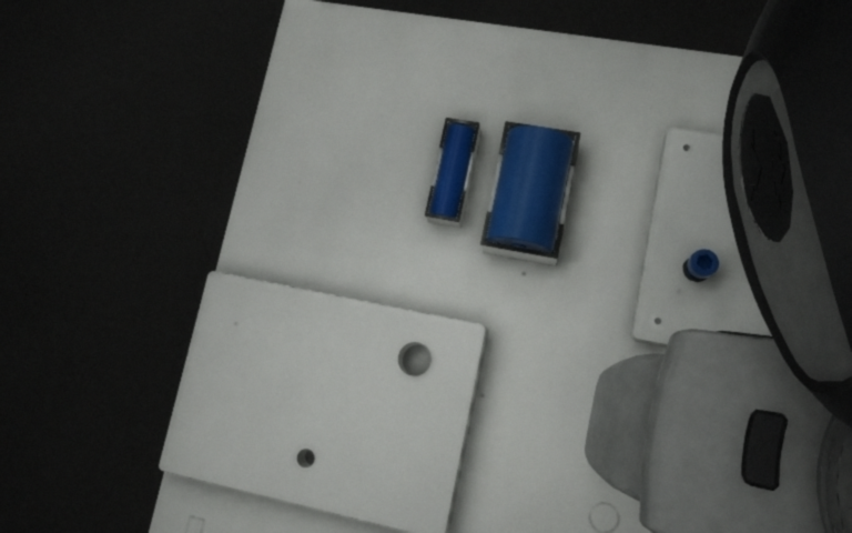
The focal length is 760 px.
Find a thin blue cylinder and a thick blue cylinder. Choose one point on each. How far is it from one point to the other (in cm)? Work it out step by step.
Thin blue cylinder: pixel (459, 133), depth: about 39.8 cm
Thick blue cylinder: pixel (537, 161), depth: about 37.1 cm
Offset across the image: about 4.1 cm
Depth offset = 39.8 - 37.1 = 2.7 cm
Total distance = sqrt(offset across the image^2 + depth offset^2) = sqrt(4.1^2 + 2.7^2) = 4.9 cm
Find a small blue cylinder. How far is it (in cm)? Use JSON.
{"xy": [703, 267], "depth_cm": 36.2}
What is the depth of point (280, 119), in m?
0.430
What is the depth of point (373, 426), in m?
0.378
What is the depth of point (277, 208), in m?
0.421
